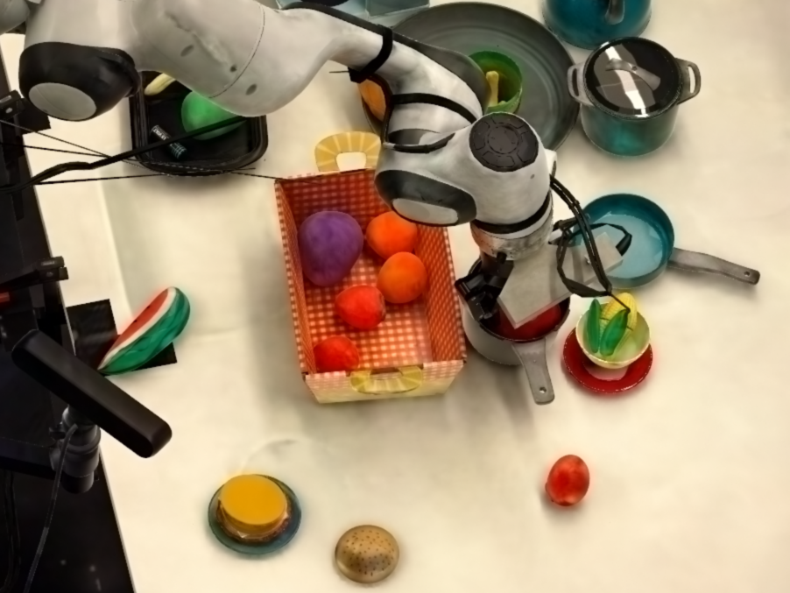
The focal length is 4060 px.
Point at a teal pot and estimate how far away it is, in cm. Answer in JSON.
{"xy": [655, 128], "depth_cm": 456.1}
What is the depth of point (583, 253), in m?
4.246
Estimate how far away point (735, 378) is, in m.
4.458
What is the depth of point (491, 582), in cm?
433.0
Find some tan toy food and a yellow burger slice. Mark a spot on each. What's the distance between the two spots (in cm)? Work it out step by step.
Tan toy food: at (357, 550), depth ~ 432.7 cm
Yellow burger slice: at (260, 500), depth ~ 433.2 cm
Offset in the image plane ~ 11.6 cm
Depth offset = 433.2 - 432.7 = 0.5 cm
Total distance = sqrt(offset in the image plane**2 + depth offset**2) = sqrt(11.6**2 + 0.5**2) = 11.6 cm
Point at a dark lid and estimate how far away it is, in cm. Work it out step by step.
Pixel: (621, 85)
Opposite edges: (582, 77), (682, 77)
Size in the image = 682 - 582 = 100 px
True size ~ 11.2 cm
Distance = focal length * true size / size in the image = 4060 * 11.2 / 100 = 454.7 cm
